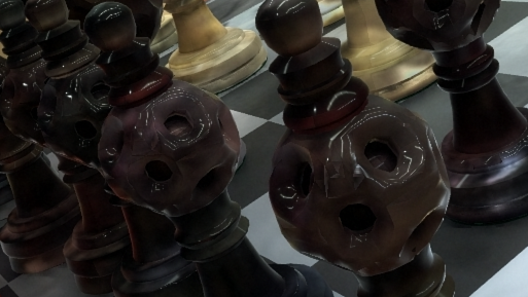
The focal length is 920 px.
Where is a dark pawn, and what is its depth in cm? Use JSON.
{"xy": [330, 159], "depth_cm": 10.2}
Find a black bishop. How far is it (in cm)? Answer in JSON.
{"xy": [441, 4], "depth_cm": 16.6}
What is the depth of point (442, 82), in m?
0.177
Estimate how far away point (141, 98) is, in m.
0.138
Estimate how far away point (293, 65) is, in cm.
10.2
